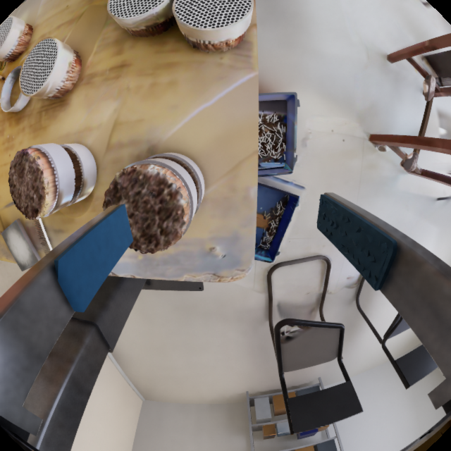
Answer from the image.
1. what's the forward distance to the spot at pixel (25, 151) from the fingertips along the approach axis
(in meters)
Depth-wise, along the approach, the spot at pixel (25, 151) lies in front of the fingers by 0.095 m.
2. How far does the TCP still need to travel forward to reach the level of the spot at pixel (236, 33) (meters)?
The approach-axis offset between the TCP and the spot at pixel (236, 33) is 0.159 m.
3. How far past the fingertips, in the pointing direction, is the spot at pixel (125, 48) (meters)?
Projected onto the approach axis, the distance from the fingertips to the spot at pixel (125, 48) comes to 0.205 m.
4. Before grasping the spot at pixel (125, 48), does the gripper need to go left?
yes
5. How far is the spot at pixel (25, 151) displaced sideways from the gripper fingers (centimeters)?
Lining my fingers up with the spot at pixel (25, 151) takes a sideways move of 23.7 cm left.
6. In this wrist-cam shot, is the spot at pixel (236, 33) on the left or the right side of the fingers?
To center on the spot at pixel (236, 33), the arm must translate right.
